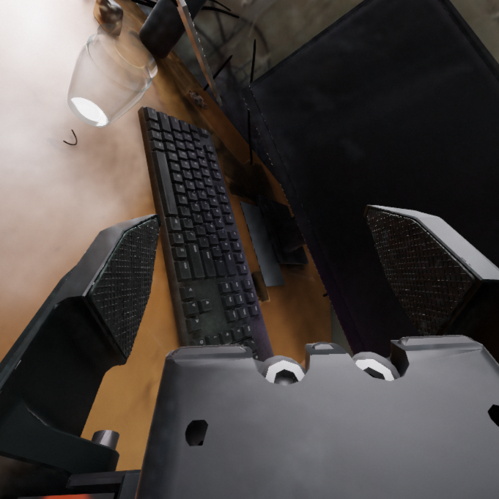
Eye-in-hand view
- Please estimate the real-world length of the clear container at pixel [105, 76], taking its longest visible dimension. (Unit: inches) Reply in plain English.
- Measured along its longest side, the clear container at pixel [105, 76] is about 4.6in.
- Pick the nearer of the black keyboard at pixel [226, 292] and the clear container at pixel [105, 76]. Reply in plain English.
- Between the black keyboard at pixel [226, 292] and the clear container at pixel [105, 76], the one more in the foreground is the clear container.
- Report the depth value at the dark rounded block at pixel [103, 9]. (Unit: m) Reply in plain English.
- From where the picture was taken, the dark rounded block at pixel [103, 9] is about 0.421m away.
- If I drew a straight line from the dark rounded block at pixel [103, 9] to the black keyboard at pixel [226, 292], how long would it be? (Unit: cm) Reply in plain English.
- The estimated distance from the black keyboard at pixel [226, 292] to the dark rounded block at pixel [103, 9] is 49.5cm.
